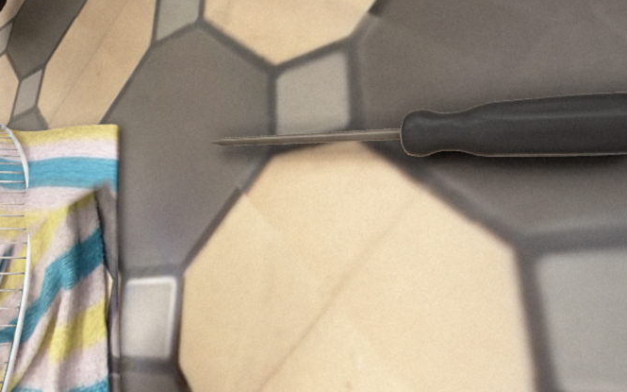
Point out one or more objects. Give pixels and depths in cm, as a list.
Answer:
- black screwdriver [502, 137]: 12.0 cm
- white wire fan cage [15, 347]: 23.4 cm

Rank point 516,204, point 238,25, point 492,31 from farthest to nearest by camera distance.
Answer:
point 238,25
point 492,31
point 516,204

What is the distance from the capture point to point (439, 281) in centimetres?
13.3

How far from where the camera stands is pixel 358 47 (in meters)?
0.18

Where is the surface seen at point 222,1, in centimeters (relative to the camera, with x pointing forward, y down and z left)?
(24.3, -12.7, 6.0)

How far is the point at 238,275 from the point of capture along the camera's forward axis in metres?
0.18

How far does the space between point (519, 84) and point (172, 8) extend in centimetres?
24.3

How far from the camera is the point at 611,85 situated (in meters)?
0.12

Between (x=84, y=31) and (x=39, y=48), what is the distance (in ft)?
0.28

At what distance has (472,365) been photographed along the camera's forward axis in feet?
0.40

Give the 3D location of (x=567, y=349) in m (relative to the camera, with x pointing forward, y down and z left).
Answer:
(0.111, 0.046, -0.076)

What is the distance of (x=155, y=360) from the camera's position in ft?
0.62

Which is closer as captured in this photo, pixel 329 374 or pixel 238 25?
pixel 329 374

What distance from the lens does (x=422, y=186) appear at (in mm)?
145

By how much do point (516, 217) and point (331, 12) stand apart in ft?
0.44

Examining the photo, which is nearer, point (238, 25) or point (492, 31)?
point (492, 31)

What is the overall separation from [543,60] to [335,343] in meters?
0.13

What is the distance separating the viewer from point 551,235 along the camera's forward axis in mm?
121
